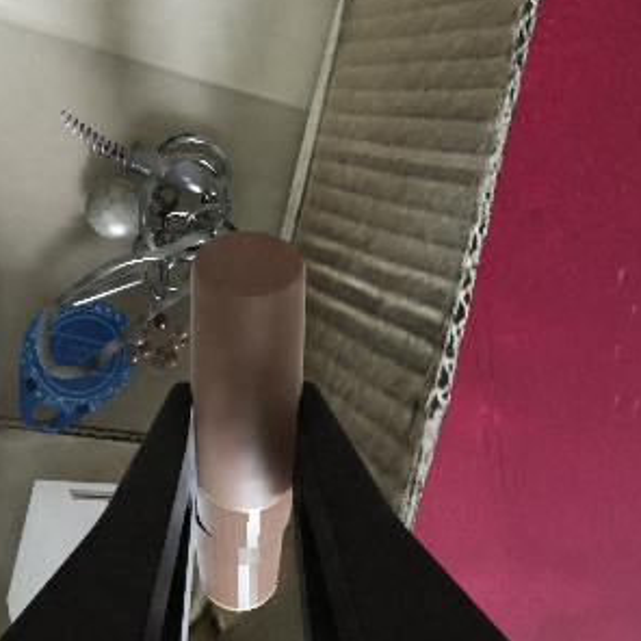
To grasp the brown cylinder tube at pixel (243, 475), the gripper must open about 1.6 cm.
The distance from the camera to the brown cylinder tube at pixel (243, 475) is 10.2 cm.
